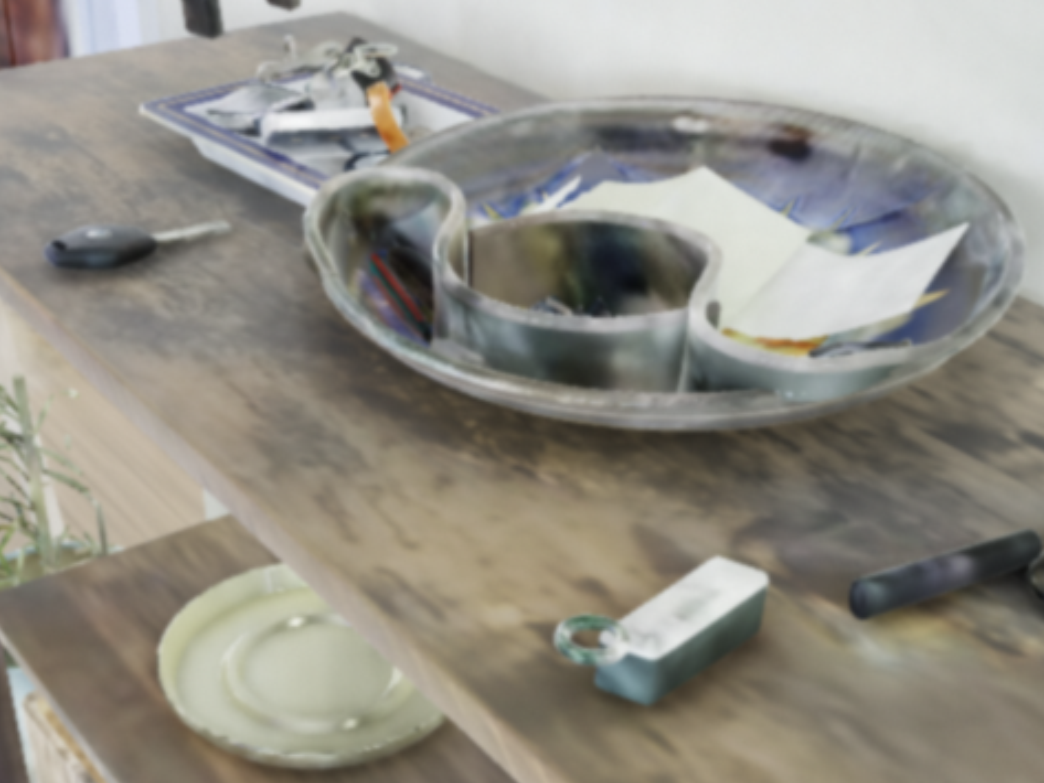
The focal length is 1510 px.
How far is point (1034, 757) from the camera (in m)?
0.41
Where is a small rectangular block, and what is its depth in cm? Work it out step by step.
Location: (685, 627)
Opposite edges: (655, 597), (690, 678)
Size in the image = √((690 - 655)² + (678 - 597)²) = 88 px
Physical size ≈ 2.5 cm
Distance = focal length × physical size / size in the image = 1510 × 2.5 / 88 = 42.9 cm
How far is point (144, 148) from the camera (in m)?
0.80
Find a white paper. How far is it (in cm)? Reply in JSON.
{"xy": [793, 292], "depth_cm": 62.5}
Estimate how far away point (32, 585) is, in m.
1.05
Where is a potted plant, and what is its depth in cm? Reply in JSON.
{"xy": [65, 556], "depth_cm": 144.2}
